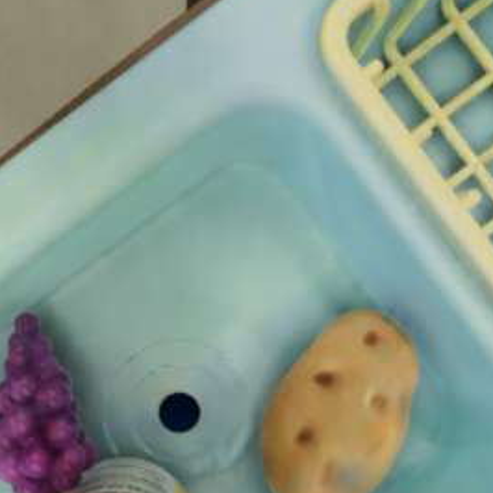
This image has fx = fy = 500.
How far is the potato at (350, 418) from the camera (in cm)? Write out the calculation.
Real span ≈ 5.1 cm
Edge pixels: (279, 383), (402, 444)
Span in pixels = sqrt((402 - 279)^2 + (444 - 383)^2) = 137 px
Distance from the camera = focal length * real span / span in pixels = 500 * 5.1 / 137 = 18.6 cm
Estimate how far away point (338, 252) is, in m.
0.215
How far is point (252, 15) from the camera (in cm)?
15.9
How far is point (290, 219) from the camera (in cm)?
21.8
